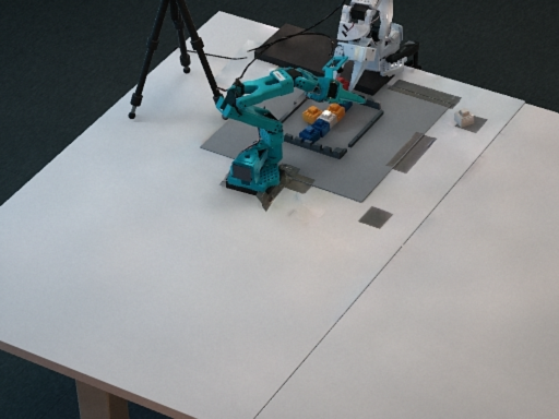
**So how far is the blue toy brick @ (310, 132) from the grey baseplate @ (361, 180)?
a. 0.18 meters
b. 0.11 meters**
a

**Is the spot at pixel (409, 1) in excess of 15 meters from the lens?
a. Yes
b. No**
b

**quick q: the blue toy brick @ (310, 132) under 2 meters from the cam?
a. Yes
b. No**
b

